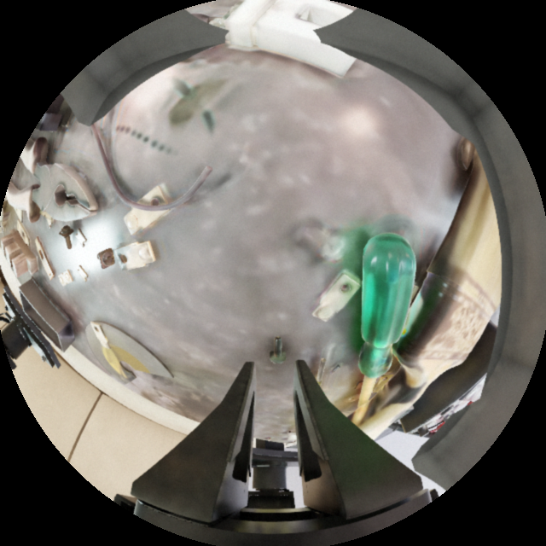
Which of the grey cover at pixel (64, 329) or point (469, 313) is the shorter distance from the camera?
Point (469, 313).
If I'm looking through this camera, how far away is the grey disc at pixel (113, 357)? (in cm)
The camera is 11.6 cm from the grey disc at pixel (113, 357).
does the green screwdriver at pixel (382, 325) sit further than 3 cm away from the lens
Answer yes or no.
yes
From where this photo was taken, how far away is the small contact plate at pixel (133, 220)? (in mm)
Depth: 69 mm.
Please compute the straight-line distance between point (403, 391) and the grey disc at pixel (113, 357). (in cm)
approx 23.5 cm
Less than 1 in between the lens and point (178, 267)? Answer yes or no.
no
